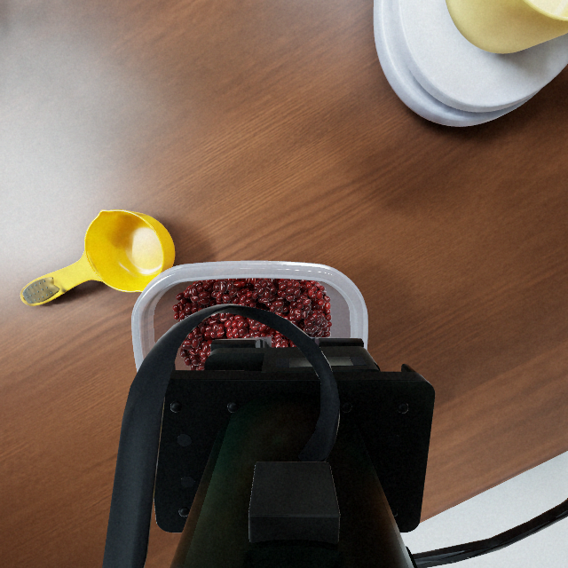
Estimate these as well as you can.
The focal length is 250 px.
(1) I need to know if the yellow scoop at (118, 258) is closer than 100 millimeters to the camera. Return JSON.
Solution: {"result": false}
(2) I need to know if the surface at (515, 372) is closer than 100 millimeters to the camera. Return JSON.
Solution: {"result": false}
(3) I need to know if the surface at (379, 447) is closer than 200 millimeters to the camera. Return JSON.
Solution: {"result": true}
